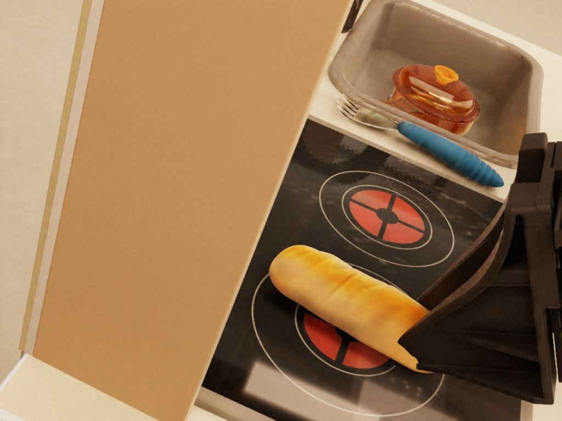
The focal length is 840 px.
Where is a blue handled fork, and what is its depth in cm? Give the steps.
Location: (460, 160)
Endpoints: (340, 100), (503, 180)
Size in pixels = √((503 − 340)² + (180 − 100)²) = 182 px
Real size ≈ 13.2 cm
Depth = focal length × real size / size in pixels = 840 × 13.2 / 182 = 60.9 cm
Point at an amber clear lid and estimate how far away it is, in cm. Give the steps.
Location: (440, 84)
Endpoints: (397, 69), (478, 109)
Size in pixels = √((478 − 397)² + (109 − 69)²) = 90 px
Real size ≈ 8.4 cm
Depth = focal length × real size / size in pixels = 840 × 8.4 / 90 = 78.4 cm
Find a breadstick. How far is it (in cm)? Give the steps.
Location: (292, 273)
Endpoints: (344, 331), (374, 278)
Size in pixels = √((374 − 344)² + (331 − 278)²) = 61 px
Real size ≈ 3.0 cm
Depth = focal length × real size / size in pixels = 840 × 3.0 / 61 = 41.3 cm
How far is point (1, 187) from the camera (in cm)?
147.0
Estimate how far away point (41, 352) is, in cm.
36.7
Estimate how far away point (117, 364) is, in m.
0.355
